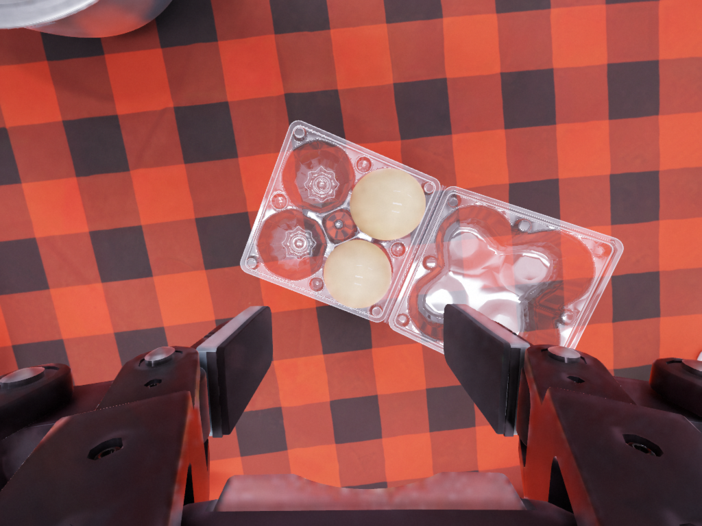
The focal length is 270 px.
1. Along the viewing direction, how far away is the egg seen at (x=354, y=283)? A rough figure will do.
6 in from the camera.
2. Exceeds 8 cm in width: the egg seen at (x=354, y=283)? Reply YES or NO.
NO
